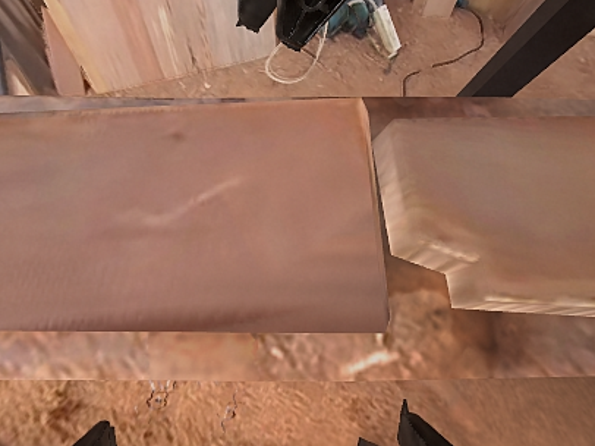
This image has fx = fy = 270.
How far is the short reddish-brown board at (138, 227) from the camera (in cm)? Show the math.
Physical size ≈ 13.0 cm
Opposite edges: (138, 107), (138, 331)
Apparent size = 331 - 107 = 224 px
Distance = focal length * physical size / apparent size = 270 * 13.0 / 224 = 15.7 cm
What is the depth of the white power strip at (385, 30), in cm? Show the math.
Physical size ≈ 15.2 cm
Opposite edges: (377, 9), (394, 52)
Apparent size = sqrt((394 - 377)^2 + (52 - 9)^2) = 46 px
Distance = focal length * physical size / apparent size = 270 * 15.2 / 46 = 89.2 cm
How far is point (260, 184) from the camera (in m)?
0.15
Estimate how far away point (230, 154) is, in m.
0.16
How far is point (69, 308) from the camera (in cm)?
13.0
